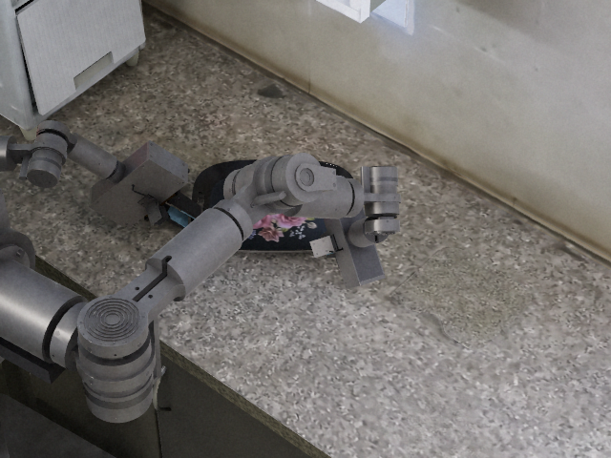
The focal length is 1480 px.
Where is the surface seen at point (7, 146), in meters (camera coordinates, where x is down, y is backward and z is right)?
(-0.128, -2.291, -0.462)

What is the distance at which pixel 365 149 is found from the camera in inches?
103.65

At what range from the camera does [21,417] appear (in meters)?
2.773

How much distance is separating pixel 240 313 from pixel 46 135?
1.368ft

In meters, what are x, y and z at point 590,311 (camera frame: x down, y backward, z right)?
(0.133, -2.381, 0.458)

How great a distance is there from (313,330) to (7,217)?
0.612m

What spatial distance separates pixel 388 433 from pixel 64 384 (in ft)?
2.705

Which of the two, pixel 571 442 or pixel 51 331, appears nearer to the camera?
pixel 51 331

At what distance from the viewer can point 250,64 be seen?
2.782 metres

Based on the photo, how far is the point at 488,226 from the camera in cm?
250.7

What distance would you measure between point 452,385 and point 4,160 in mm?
774

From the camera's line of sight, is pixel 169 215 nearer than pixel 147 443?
Yes

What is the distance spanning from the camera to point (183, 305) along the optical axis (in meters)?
2.387

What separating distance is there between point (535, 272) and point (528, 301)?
0.209 ft

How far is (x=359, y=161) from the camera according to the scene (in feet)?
8.568

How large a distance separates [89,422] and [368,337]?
2.425 feet

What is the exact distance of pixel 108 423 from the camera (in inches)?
109.25

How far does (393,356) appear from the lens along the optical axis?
7.606 feet

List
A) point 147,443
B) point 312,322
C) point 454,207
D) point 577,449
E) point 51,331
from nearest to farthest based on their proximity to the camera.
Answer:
point 51,331 → point 577,449 → point 312,322 → point 454,207 → point 147,443

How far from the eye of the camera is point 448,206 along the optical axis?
253.8 centimetres

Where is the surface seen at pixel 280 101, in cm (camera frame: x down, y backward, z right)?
(-23.4, -271.7, -4.6)

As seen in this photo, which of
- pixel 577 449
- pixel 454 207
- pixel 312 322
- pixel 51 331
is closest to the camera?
pixel 51 331

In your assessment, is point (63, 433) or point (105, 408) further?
point (63, 433)
